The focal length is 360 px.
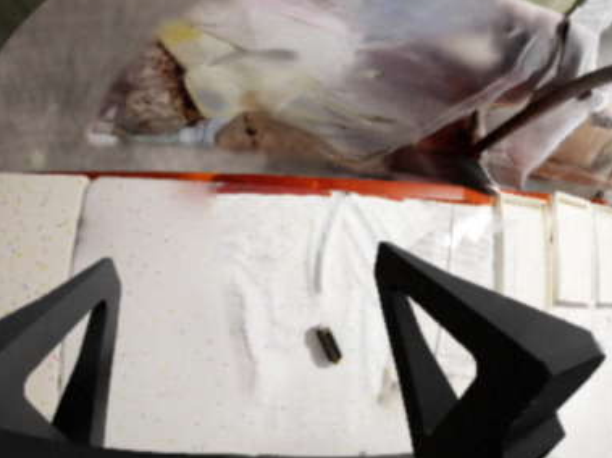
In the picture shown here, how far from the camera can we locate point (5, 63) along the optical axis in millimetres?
688

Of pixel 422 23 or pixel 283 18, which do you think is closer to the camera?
pixel 422 23

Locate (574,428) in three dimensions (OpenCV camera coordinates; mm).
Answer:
(602, 428, 560)

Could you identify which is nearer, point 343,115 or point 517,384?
point 517,384

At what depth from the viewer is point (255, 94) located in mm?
871

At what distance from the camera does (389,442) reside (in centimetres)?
52.2

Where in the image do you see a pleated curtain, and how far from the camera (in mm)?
(595, 10), 376 mm

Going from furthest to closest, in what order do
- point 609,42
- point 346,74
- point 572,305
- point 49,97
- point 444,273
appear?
point 49,97 → point 346,74 → point 572,305 → point 609,42 → point 444,273

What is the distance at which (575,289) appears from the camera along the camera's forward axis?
2.018 ft

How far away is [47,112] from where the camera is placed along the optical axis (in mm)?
981

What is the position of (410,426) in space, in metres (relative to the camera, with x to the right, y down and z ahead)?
(0.034, 0.060, 0.096)

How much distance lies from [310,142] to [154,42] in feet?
1.520

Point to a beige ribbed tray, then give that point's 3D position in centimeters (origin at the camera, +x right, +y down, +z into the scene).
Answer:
[582,281], at (59.8, 11.4, 62.0)

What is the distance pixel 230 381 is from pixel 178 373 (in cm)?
8.2

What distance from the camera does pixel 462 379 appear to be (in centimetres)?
56.1

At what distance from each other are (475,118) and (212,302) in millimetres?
655

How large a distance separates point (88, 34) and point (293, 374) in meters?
0.923

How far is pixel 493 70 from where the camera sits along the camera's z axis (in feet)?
1.737

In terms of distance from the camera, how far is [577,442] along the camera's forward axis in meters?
0.553
